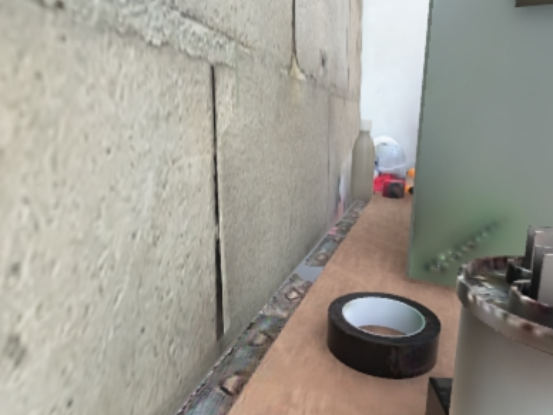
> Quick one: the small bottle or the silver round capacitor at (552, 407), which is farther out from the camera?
small bottle
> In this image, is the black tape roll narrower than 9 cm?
Yes
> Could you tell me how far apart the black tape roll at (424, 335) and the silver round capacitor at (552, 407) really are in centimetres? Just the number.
14.0
